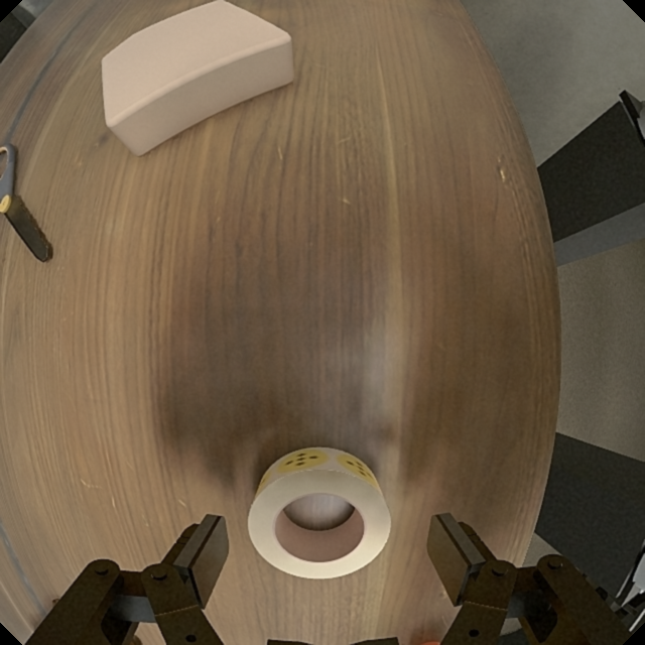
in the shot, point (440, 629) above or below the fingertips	below
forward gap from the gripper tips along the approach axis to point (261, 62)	0.6 centimetres
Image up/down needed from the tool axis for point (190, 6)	up
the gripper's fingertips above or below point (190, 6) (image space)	below
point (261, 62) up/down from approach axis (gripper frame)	up: 23.4 centimetres
